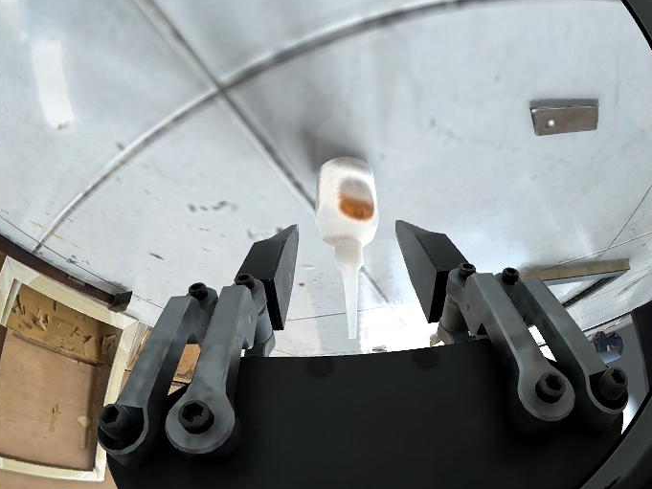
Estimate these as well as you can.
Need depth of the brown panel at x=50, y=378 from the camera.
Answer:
The depth is 26.2 centimeters.
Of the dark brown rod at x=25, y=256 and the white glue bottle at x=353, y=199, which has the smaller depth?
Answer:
I'd say the white glue bottle.
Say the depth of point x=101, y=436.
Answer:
That's 2.7 centimeters.
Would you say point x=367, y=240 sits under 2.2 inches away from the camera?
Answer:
no
